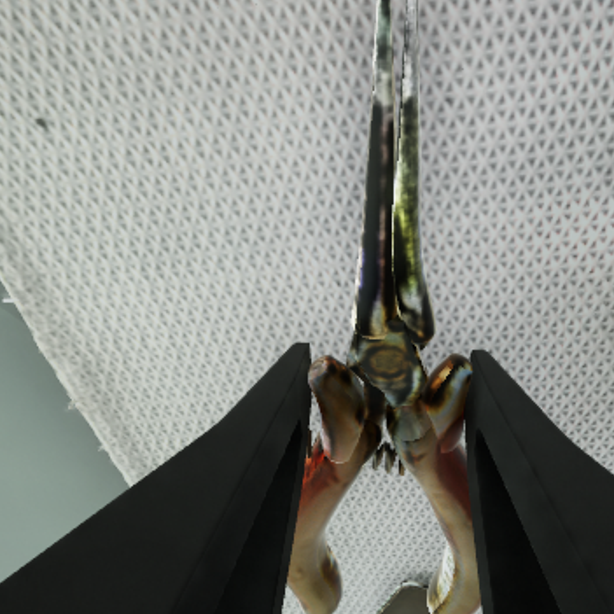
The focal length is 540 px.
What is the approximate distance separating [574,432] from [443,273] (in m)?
0.065

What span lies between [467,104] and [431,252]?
0.034 meters

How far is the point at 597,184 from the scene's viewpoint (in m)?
0.106

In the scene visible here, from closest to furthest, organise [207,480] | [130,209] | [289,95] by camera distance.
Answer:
[207,480]
[289,95]
[130,209]

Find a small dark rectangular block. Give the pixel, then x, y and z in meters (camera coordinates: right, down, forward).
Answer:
(411, 595), at (0.038, 0.103, 0.197)

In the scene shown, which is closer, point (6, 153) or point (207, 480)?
point (207, 480)

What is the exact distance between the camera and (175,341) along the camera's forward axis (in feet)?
0.482

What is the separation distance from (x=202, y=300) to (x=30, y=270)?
4.2 cm

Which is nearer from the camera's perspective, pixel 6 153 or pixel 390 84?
pixel 390 84

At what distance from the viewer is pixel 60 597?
0.160ft

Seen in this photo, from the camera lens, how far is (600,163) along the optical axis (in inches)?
4.07

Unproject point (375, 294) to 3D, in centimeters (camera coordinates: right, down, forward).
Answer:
(1.2, -0.2, 9.1)

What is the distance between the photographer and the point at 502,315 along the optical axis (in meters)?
0.128

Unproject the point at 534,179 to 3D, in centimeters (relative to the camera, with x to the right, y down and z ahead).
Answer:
(4.8, -2.7, 10.7)

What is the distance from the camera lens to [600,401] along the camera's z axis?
0.139 metres

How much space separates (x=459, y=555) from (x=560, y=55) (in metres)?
0.109

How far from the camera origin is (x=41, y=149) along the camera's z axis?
121mm

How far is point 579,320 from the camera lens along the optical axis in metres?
0.125

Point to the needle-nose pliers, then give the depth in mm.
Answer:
(382, 315), 93 mm
